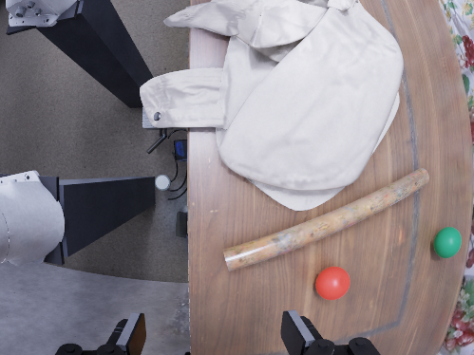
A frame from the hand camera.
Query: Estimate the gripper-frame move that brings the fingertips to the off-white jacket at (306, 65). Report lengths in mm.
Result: right: 141 millimeters / up: 245 millimeters / forward: 183 millimeters
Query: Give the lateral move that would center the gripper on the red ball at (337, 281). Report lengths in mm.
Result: right: 213 millimeters
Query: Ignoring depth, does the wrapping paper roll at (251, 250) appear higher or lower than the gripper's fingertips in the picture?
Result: higher
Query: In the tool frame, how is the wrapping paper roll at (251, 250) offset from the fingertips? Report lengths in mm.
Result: right: 67 millimeters / down: 30 millimeters / forward: 243 millimeters
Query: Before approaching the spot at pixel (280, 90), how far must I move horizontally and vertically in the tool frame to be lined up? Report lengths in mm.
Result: right: 101 millimeters / up: 206 millimeters
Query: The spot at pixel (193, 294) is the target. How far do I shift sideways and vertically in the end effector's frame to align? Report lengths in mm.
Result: left: 25 millimeters / down: 127 millimeters
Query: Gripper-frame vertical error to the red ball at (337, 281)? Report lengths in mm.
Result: down: 94 millimeters
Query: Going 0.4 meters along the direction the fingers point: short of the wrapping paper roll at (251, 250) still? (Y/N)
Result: N
